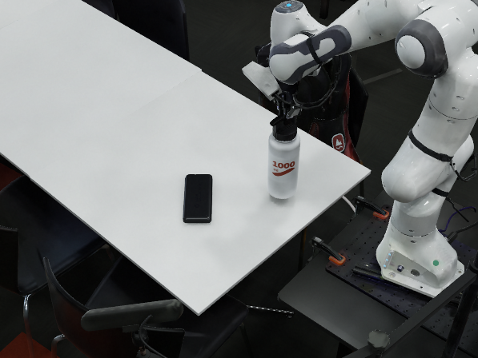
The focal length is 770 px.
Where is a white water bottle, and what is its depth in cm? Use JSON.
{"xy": [280, 187], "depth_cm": 224.4}
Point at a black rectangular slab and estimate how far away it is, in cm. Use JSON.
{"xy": [196, 202], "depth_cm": 230.4}
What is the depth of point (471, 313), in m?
1.910
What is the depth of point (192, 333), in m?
2.318
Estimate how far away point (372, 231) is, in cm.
210.4
